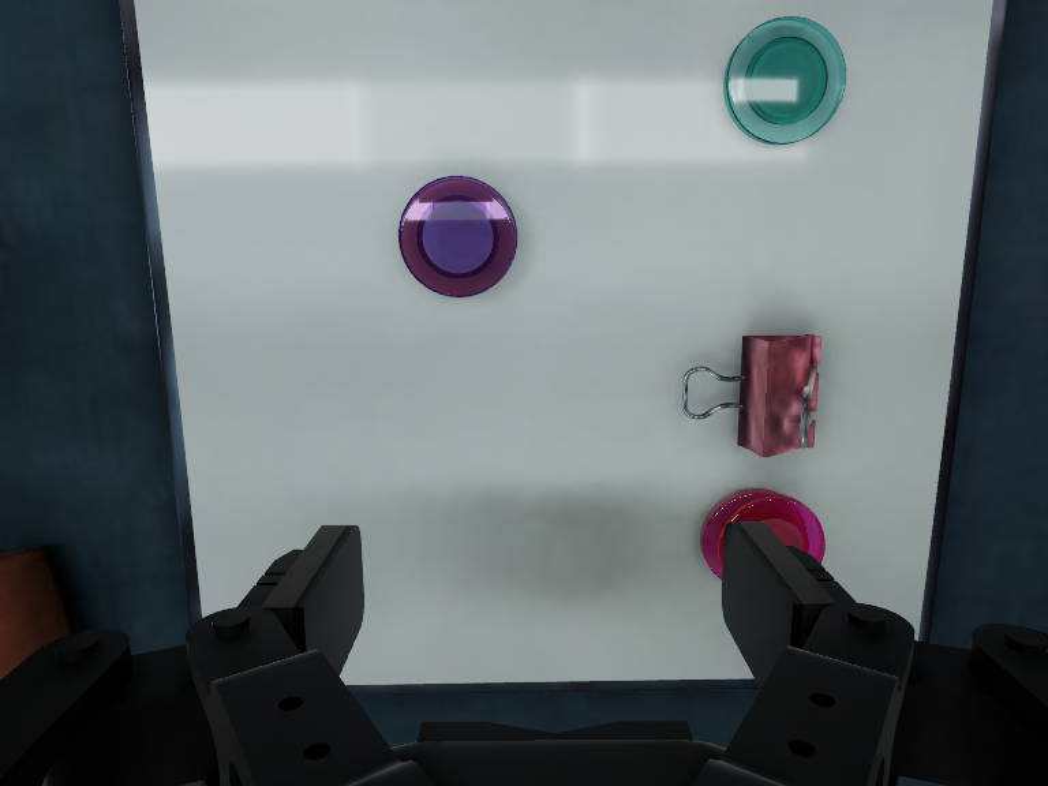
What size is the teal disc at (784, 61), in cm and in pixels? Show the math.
Real size ≈ 3.1 cm
Endpoints: (784, 16), (784, 144)
Size in the image = 144 - 16 = 128 px
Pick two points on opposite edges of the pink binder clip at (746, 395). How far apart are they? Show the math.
Real size ≈ 3.7 cm
Endpoints: (682, 395), (817, 395)
Size in the image = 817 - 682 = 135 px
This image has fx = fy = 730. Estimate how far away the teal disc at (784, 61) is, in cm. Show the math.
Depth = focal length * real size / size in the image = 730 * 3.1 / 128 = 17.7 cm
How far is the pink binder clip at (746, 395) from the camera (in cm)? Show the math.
Depth = focal length * real size / size in the image = 730 * 3.7 / 135 = 20.0 cm
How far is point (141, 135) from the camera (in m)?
0.19
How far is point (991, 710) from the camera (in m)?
0.09
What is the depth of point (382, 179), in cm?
19.4
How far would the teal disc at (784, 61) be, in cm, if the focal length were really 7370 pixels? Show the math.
Depth = focal length * real size / size in the image = 7370 * 3.1 / 128 = 178.5 cm
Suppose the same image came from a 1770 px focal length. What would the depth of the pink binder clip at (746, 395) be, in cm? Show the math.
Depth = focal length * real size / size in the image = 1770 * 3.7 / 135 = 48.5 cm
